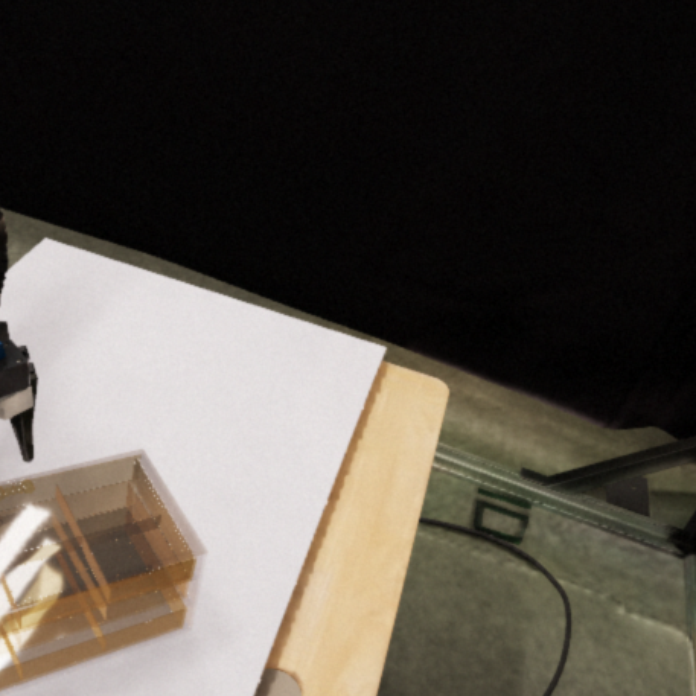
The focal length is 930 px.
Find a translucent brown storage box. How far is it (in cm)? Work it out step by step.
Pixel: (38, 582)
Endpoints: (8, 479), (74, 671)
Size in pixels = √((74 − 8)² + (671 − 479)²) = 203 px
Real size ≈ 16.7 cm
Distance from the camera = focal length × real size / size in pixels = 930 × 16.7 / 203 = 76.5 cm
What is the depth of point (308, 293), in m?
2.12
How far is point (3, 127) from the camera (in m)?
2.13
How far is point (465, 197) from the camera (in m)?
1.83
